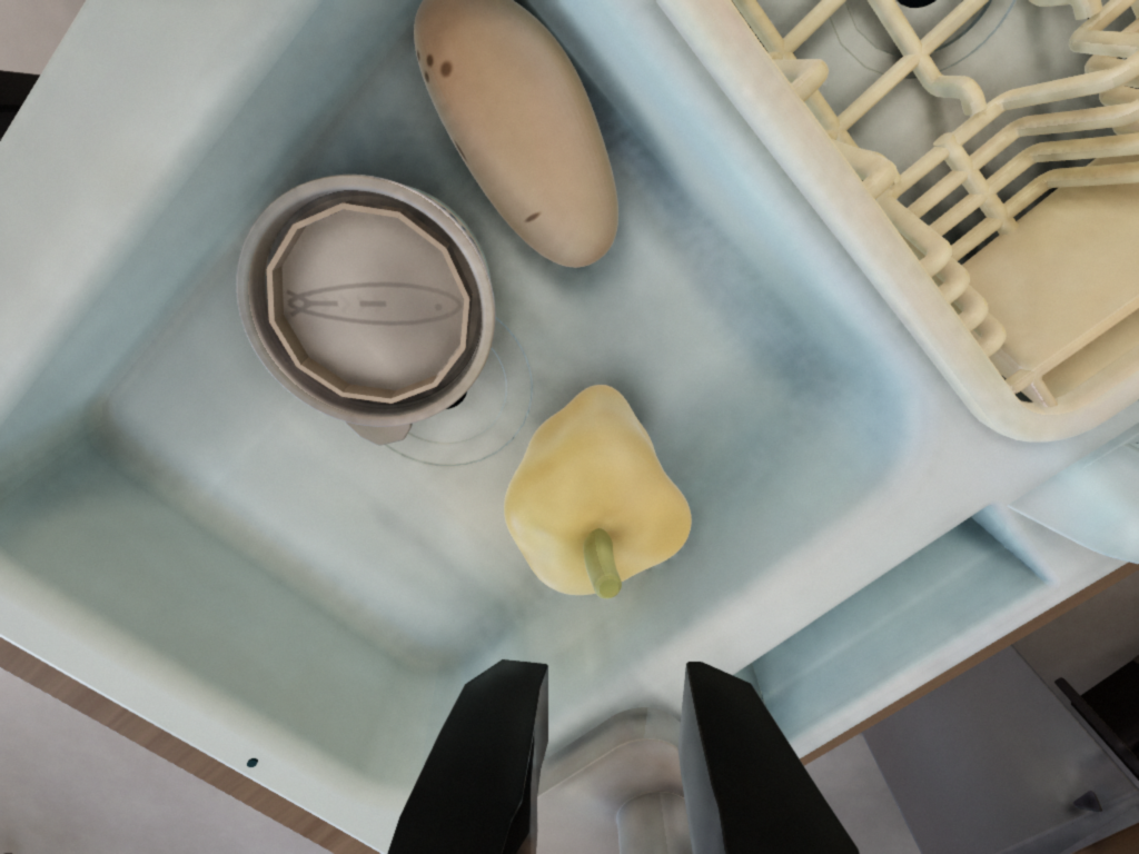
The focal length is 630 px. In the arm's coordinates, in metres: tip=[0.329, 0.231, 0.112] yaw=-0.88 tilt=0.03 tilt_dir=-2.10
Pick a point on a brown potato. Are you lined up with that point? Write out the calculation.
Brown potato: at (505, 60)
Spot straight below the gripper: (602, 596)
Gap right in the image ≈ -0.021 m
Gap up in the image ≈ 0.112 m
Image right, in the arm's axes = (cos(yaw), sin(yaw)) = (cos(-0.88), sin(-0.88)) = (0.637, -0.771)
Image up, in the arm's axes = (-sin(yaw), cos(yaw)) = (0.771, 0.637)
Move = gap right × image right + gap up × image up = -0.021 × (0.637, -0.771) + 0.112 × (0.771, 0.637) = (0.073, 0.088) m
Target = tip + move = (0.329, 0.231) + (0.073, 0.088) = (0.402, 0.319) m
Length of the move = √(0.073² + 0.088²) = 0.114 m
Lined up (within 0.02 m)? 0.114 ≥ 0.02, so no
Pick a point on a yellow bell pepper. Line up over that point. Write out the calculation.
Yellow bell pepper: at (568, 479)
Spot straight below the gripper: (602, 596)
Gap right in the image ≈ -0.007 m
Gap up in the image ≈ 0.020 m
Image right, in the arm's axes = (cos(yaw), sin(yaw)) = (cos(-0.88), sin(-0.88)) = (0.637, -0.771)
Image up, in the arm's axes = (-sin(yaw), cos(yaw)) = (0.771, 0.637)
Move = gap right × image right + gap up × image up = -0.007 × (0.637, -0.771) + 0.020 × (0.771, 0.637) = (0.011, 0.018) m
Target = tip + move = (0.329, 0.231) + (0.011, 0.018) = (0.340, 0.249) m
Length of the move = √(0.011² + 0.018²) = 0.021 m
Lined up already (within 0.02 m)? 0.021 ≥ 0.02, so no
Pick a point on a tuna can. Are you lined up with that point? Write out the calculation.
Tuna can: at (274, 298)
Spot straight below the gripper: (602, 596)
Gap right in the image ≈ -0.083 m
Gap up in the image ≈ 0.060 m
Image right, in the arm's axes = (cos(yaw), sin(yaw)) = (cos(-0.88), sin(-0.88)) = (0.637, -0.771)
Image up, in the arm's axes = (-sin(yaw), cos(yaw)) = (0.771, 0.637)
Move = gap right × image right + gap up × image up = -0.083 × (0.637, -0.771) + 0.060 × (0.771, 0.637) = (-0.007, 0.102) m
Target = tip + move = (0.329, 0.231) + (-0.007, 0.102) = (0.322, 0.333) m
Length of the move = √((-0.007)² + 0.102²) = 0.102 m
Lined up (within 0.02 m)? 0.102 ≥ 0.02, so no
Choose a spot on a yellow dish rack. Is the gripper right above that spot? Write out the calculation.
Yellow dish rack: at (1042, 294)
Spot straight below the gripper: (602, 596)
Gap right in the image ≈ 0.108 m
Gap up in the image ≈ 0.063 m
Image right, in the arm's axes = (cos(yaw), sin(yaw)) = (cos(-0.88), sin(-0.88)) = (0.637, -0.771)
Image up, in the arm's axes = (-sin(yaw), cos(yaw)) = (0.771, 0.637)
Move = gap right × image right + gap up × image up = 0.108 × (0.637, -0.771) + 0.063 × (0.771, 0.637) = (0.117, -0.043) m
Target = tip + move = (0.329, 0.231) + (0.117, -0.043) = (0.446, 0.188) m
Length of the move = √(0.117² + (-0.043)²) = 0.125 m
Lined up (within 0.02 m)? 0.125 ≥ 0.02, so no
